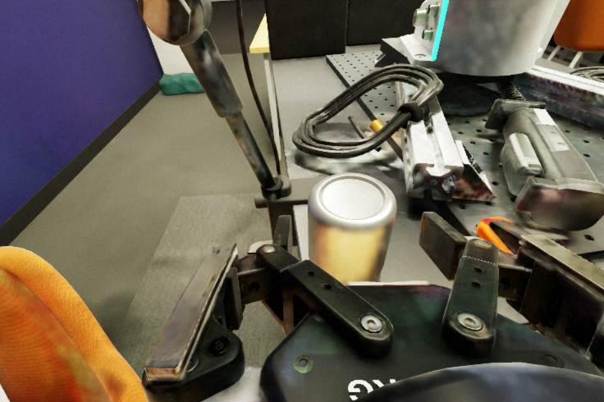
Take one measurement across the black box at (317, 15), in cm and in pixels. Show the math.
Real size ≈ 18.6 cm
Endpoints: (266, 19), (346, 13)
Size in the image = √((346 − 266)² + (19 − 13)²) = 80 px
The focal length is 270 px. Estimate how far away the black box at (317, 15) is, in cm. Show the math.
Distance from the camera = focal length × real size ÷ size in the image = 270 × 18.6 ÷ 80 = 62.8 cm
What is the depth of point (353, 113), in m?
0.435
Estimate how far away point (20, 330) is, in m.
0.430
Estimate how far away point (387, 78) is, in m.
0.354
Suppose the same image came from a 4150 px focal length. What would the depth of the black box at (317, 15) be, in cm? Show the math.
Distance from the camera = focal length × real size ÷ size in the image = 4150 × 18.6 ÷ 80 = 964.9 cm
